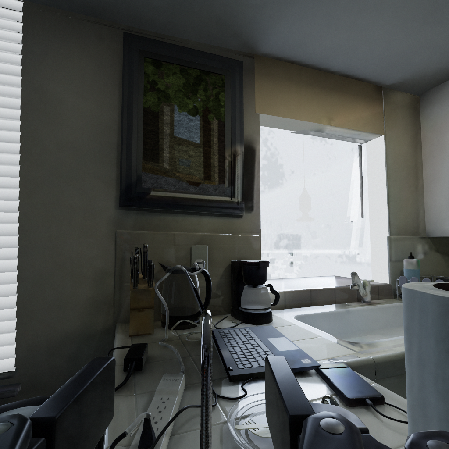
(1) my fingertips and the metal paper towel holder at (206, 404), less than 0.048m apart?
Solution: yes
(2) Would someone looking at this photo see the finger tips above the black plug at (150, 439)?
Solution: yes
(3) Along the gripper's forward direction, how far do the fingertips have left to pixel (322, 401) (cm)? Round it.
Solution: roughly 5cm
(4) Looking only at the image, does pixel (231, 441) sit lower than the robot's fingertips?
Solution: yes
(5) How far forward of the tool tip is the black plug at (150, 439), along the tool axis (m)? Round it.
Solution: roughly 0.31m
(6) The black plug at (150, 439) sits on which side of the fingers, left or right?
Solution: left
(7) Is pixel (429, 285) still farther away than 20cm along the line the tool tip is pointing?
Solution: no
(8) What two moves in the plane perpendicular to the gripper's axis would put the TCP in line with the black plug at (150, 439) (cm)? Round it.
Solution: 10cm left, 23cm down
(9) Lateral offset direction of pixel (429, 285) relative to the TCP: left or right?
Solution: right
